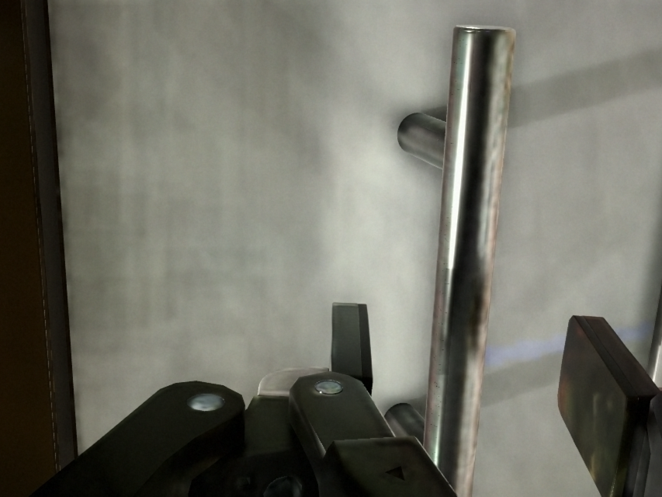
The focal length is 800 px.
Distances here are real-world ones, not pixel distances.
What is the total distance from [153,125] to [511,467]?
0.465 feet

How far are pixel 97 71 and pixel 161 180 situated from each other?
0.084 ft

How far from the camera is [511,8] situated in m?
0.188

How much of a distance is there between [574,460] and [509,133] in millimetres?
106

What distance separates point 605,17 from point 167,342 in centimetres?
13.2

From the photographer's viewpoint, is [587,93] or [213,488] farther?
[587,93]

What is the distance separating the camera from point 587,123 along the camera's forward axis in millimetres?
205

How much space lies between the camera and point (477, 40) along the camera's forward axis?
0.150 m

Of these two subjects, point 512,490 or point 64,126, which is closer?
point 64,126

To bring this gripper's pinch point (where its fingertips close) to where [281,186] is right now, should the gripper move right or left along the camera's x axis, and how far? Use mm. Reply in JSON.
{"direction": "left", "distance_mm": 38}

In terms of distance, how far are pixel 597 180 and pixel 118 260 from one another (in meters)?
0.124

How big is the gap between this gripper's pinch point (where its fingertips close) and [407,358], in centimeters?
4.0

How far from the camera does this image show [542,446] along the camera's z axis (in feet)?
0.768

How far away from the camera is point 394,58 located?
18.2 cm

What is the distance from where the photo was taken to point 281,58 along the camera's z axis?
0.173 meters

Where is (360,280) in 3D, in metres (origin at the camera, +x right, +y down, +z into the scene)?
(0.007, 0.008, 0.196)

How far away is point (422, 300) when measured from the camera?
0.204 meters

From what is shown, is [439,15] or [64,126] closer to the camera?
[64,126]

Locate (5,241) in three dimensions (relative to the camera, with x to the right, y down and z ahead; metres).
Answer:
(-0.062, -0.001, 0.155)

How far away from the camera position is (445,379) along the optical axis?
173 mm

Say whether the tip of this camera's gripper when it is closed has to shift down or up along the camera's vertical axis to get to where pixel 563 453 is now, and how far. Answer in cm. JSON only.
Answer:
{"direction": "down", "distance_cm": 4.0}

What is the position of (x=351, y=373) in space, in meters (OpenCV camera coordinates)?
(0.003, 0.020, 0.130)

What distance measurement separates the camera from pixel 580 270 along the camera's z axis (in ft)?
0.718

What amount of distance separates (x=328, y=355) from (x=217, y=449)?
0.091m

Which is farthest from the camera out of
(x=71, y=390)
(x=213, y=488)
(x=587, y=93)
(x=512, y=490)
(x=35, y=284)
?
(x=512, y=490)

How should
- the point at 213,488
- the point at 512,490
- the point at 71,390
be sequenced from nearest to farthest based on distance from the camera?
the point at 213,488, the point at 71,390, the point at 512,490

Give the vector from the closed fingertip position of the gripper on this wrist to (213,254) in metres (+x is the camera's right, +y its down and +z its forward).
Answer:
(-0.054, -0.020, 0.012)
